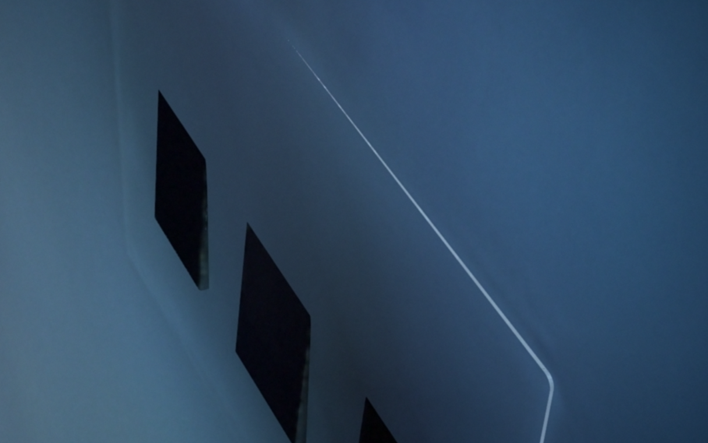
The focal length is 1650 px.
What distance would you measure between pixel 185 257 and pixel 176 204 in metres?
0.01

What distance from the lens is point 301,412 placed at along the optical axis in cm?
30.6

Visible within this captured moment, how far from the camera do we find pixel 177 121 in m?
0.33

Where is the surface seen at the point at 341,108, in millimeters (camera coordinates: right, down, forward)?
(-2, -17, 250)

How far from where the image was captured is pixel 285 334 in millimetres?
303

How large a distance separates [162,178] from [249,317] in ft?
0.14

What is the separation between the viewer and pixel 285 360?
1.005 ft

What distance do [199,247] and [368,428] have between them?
73 mm

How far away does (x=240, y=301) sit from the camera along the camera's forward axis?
32.1 cm

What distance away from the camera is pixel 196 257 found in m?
0.34

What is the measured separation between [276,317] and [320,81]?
0.07m

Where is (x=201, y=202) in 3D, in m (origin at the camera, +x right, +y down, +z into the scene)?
(-0.030, -0.004, 0.328)

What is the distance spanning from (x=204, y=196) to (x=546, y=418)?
126mm

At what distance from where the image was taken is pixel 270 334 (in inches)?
12.21

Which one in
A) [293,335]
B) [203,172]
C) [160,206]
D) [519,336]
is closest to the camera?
[519,336]

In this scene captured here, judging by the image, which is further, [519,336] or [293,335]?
[293,335]

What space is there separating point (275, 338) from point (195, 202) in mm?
38

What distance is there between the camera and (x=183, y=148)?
0.33 meters

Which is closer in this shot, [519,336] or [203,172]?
[519,336]

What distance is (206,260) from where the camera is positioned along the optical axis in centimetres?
33.7

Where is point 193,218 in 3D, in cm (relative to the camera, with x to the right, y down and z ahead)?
(-3.3, -0.1, 33.5)

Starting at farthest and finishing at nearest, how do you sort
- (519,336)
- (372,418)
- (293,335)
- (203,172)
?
(203,172), (293,335), (372,418), (519,336)

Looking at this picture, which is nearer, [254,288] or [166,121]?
[254,288]
